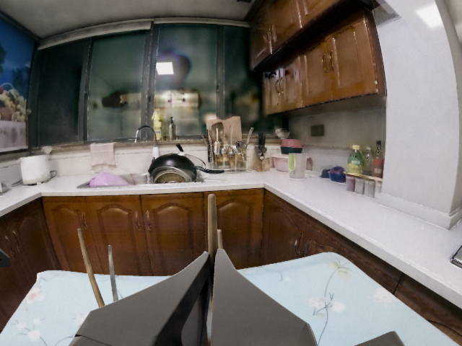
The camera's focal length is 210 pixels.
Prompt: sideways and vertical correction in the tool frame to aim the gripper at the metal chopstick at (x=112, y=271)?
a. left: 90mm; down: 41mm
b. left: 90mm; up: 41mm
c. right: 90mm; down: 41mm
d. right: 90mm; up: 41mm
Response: a

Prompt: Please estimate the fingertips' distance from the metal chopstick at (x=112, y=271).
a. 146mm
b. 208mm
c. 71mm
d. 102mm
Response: d

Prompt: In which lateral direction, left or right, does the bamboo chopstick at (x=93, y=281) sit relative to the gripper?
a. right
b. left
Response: b

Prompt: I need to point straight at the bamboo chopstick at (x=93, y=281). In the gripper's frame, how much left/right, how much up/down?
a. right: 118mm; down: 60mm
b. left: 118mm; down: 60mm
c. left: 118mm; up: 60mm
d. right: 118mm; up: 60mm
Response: b

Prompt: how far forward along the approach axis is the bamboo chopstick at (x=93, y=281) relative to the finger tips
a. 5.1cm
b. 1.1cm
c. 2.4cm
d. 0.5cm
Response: c

